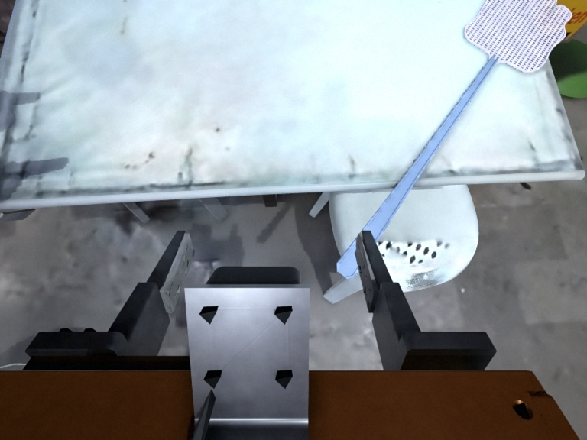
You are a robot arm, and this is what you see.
Tell me the distance between the camera and the fly swatter at (403, 188).
34.8 cm
Tell me the distance between the camera and the point at (574, 295).
101.3 cm
Tell me the distance between the camera and the point at (510, 68).
39.5 cm
Tell me the distance between the camera and the point at (513, 339).
97.8 cm
Tell me the distance between the camera and the point at (111, 168).
35.9 cm
Tell me the distance between the camera and the point at (246, 244).
105.6 cm
